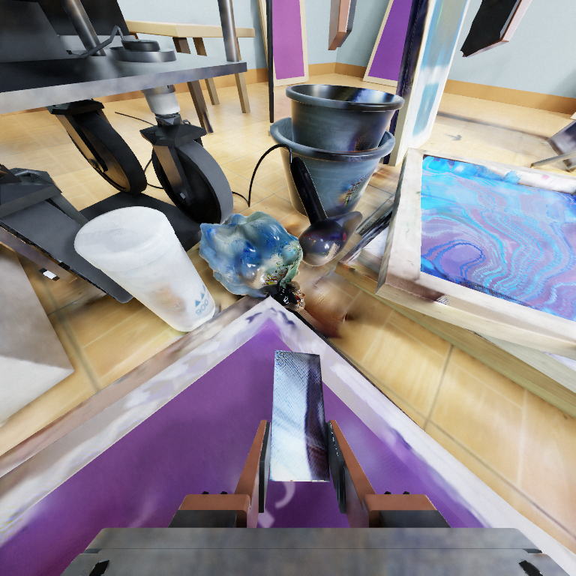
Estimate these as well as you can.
Query: Depth estimate for the point at 433,418, please. Measure in millimetres.
Result: ~279 mm.
Query: Quick one: the point at 0,99 nearer the lens than the white container at 187,296?
Result: Yep.
Query: Depth-wise, the point at 147,373 or the dark bucket at 370,117: which comes first?
Result: The point at 147,373.
Query: Between the point at 370,96 and the card at 290,403, which is further from where the shot was taken?
Result: The point at 370,96.
Query: the point at 247,181 vs the black hair dryer at 316,253, which is further away
Result: The point at 247,181.
Query: Camera-to-point at 389,250 range? Measure in millimetres.
Result: ~298 mm.
Query: Tell me the distance between the card at 290,403 and the dark bucket at 370,117. Measure in millimetres.
Result: ~490 mm.
